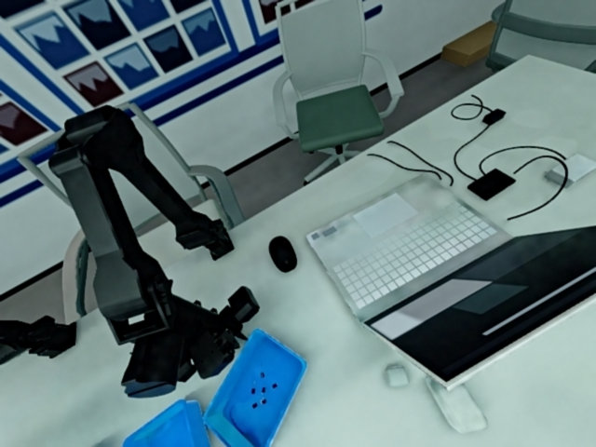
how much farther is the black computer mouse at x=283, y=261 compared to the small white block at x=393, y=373 about 0.154 metres
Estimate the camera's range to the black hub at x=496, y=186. about 0.543 metres
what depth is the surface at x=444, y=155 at about 0.641 metres
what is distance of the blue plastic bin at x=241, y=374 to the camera about 0.460 metres
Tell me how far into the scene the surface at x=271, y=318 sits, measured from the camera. about 0.510 metres
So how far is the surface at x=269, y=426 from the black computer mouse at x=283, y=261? about 0.308 metres
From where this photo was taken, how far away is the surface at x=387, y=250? about 0.509 metres
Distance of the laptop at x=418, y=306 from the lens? about 0.379 metres
